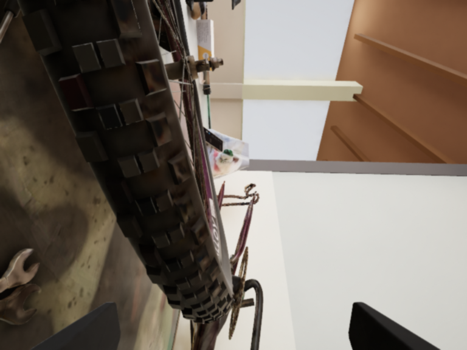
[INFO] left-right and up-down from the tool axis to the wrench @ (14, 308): 7.6 in left and 4.4 in down
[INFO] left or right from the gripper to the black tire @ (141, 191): Left
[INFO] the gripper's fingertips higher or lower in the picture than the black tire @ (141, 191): Lower
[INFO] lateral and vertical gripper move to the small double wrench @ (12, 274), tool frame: 7.4 in left and 3.1 in down
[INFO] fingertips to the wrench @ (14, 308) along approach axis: 4.8 in
